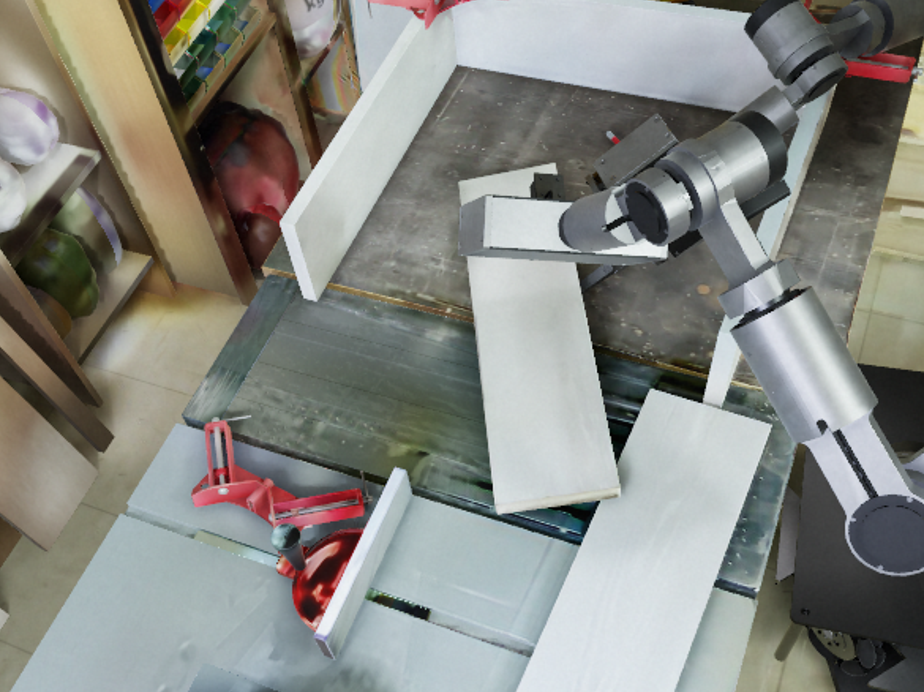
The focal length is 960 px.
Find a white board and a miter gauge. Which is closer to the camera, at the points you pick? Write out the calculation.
White board: at (602, 684), depth ≈ 84.7 cm
Miter gauge: at (337, 564), depth ≈ 95.4 cm
Depths: 84.7 < 95.4
Closer: white board
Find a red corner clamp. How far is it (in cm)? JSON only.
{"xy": [305, 509], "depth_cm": 98.2}
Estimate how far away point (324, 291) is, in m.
1.168
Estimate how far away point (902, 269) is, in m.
2.152
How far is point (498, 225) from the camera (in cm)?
77.4
